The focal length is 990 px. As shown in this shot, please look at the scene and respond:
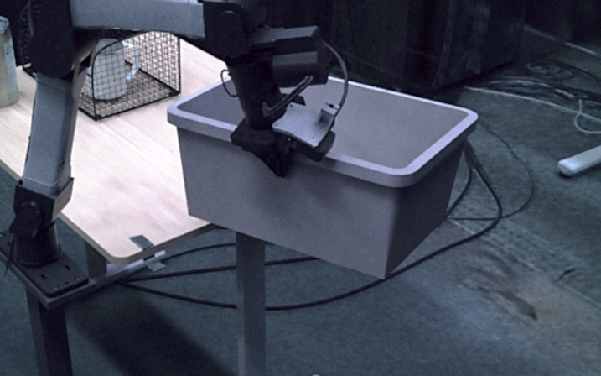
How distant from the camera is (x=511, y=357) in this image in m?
2.311

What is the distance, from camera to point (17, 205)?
4.730 feet

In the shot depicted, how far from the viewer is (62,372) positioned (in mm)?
1623

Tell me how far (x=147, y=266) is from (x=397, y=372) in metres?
0.734

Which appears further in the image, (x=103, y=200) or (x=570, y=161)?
(x=570, y=161)

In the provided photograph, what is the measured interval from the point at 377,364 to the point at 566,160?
112.6cm

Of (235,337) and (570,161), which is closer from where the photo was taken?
(235,337)

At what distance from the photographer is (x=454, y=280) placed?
2.572 metres

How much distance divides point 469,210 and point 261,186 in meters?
1.552

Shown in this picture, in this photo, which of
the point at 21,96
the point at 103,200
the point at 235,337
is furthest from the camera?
the point at 235,337

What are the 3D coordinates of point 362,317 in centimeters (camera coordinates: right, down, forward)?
(15.3, 32.0, 243.2)

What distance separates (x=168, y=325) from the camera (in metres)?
2.394

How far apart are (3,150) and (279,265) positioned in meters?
0.947

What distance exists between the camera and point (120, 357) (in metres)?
2.290

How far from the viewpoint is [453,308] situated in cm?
247.0

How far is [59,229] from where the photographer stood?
9.041 ft

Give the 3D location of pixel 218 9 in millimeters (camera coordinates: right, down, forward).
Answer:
(-101, -219, 1215)
